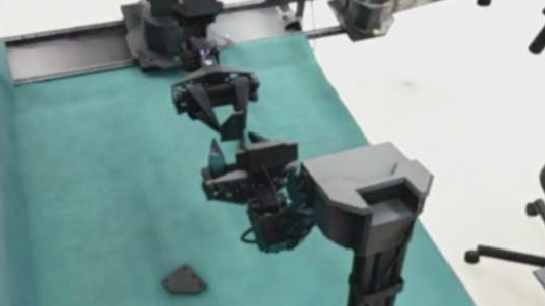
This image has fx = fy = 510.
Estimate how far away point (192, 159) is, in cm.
103.4
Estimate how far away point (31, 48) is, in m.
1.231
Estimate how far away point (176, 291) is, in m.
0.842
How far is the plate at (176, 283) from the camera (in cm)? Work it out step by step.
Real size ~ 5.1 cm
Edges: (174, 293), (195, 272)
Size in the image = sqrt((195 - 174)**2 + (293 - 272)**2) = 30 px
Distance = focal length * real size / size in the image = 510 * 5.1 / 30 = 86.7 cm
